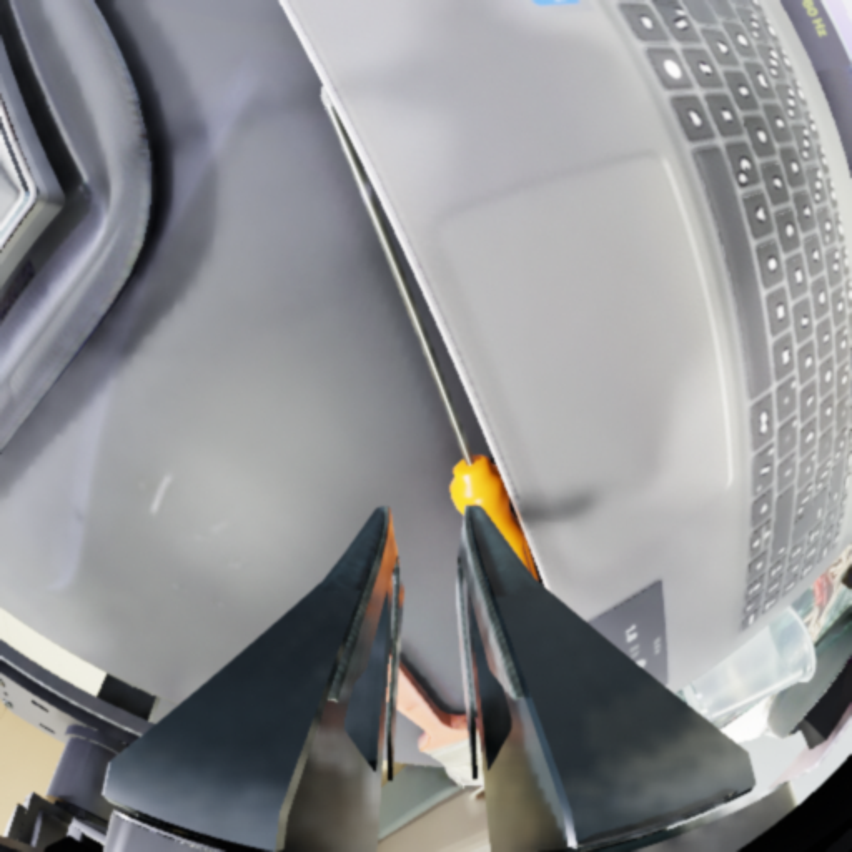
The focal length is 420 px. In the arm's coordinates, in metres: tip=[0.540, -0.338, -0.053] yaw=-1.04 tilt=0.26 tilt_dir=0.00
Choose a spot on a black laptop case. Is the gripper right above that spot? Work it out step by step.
Black laptop case: pixel (102, 253)
Where the gripper would land: (407, 456)
Error right in the image ≈ -0.092 m
Error up in the image ≈ 0.077 m
Image right, in the arm's axes = (cos(yaw), sin(yaw)) = (cos(-1.04), sin(-1.04)) = (0.506, -0.862)
Image up, in the arm's axes = (-sin(yaw), cos(yaw)) = (0.862, 0.506)
Move = error right × image right + error up × image up = -0.092 × (0.506, -0.862) + 0.077 × (0.862, 0.506) = (0.020, 0.118) m
New position = tip + move = (0.540, -0.338) + (0.020, 0.118) = (0.560, -0.220) m
Length of the move = √(0.020² + 0.118²) = 0.120 m
Lined up (within 0.02 m)? 0.120 ≥ 0.02, so no
